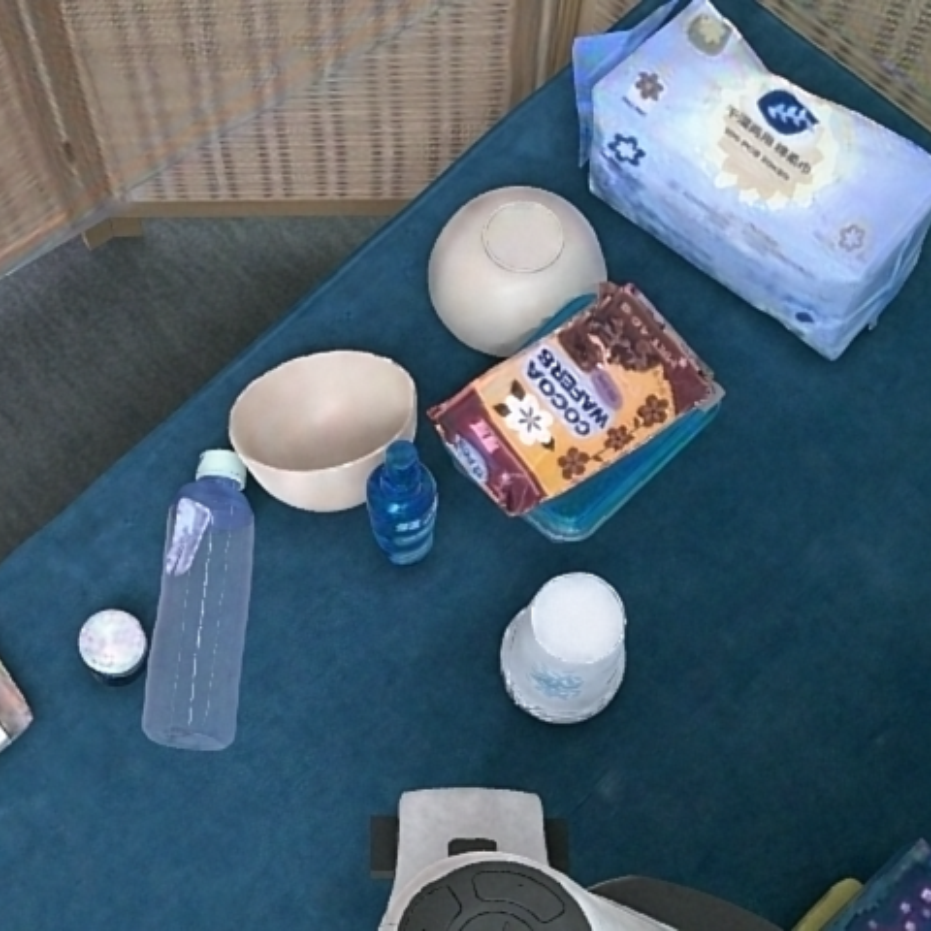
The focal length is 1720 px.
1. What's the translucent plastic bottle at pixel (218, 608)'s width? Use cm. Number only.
5.5
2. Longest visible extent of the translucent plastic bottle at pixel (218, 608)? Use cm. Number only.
16.6
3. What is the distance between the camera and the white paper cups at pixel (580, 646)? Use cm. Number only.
95.8
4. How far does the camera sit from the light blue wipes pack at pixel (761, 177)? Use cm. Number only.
106.4
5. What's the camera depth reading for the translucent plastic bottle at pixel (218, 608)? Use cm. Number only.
102.6
